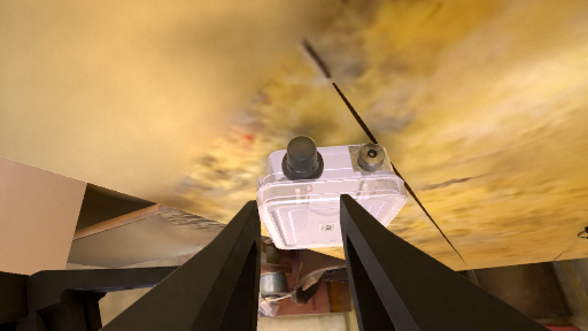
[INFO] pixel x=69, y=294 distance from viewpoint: 17 centimetres
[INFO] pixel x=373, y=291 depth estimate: 10 centimetres
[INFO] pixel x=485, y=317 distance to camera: 5 centimetres
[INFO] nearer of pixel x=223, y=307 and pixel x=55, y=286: pixel x=223, y=307
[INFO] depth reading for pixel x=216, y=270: 7 centimetres
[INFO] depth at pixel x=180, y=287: 6 centimetres
